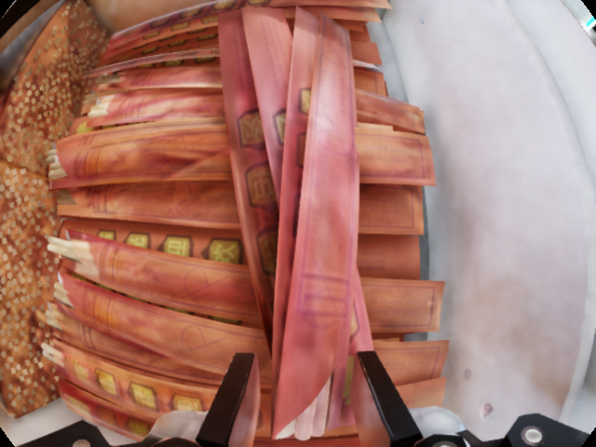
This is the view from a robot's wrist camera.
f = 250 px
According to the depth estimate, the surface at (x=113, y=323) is 93 mm from the camera.
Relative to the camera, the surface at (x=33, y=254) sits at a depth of 98 mm.
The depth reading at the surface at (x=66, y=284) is 97 mm.
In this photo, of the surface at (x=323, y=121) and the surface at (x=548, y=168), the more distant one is the surface at (x=323, y=121).
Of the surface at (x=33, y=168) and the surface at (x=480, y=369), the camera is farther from the surface at (x=33, y=168).
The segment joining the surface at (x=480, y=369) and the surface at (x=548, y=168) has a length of 85 mm.
